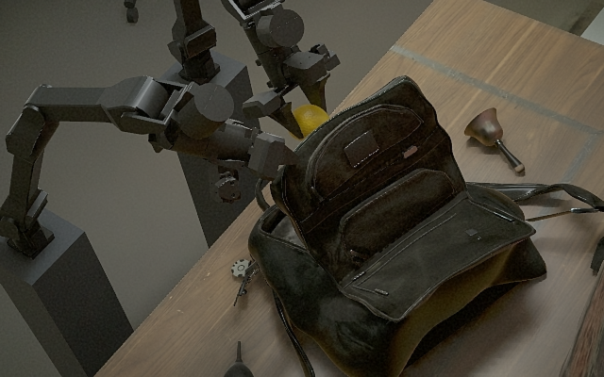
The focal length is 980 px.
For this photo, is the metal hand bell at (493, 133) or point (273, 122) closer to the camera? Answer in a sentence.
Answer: Measured from the camera, the closer of the metal hand bell at (493, 133) and point (273, 122) is the metal hand bell at (493, 133).
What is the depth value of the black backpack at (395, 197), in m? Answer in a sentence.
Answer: The black backpack at (395, 197) appears at a camera distance of 1.53 m.
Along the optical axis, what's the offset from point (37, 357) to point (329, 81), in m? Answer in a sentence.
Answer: Point (329, 81) is more remote from the camera than point (37, 357) by 0.53 m.
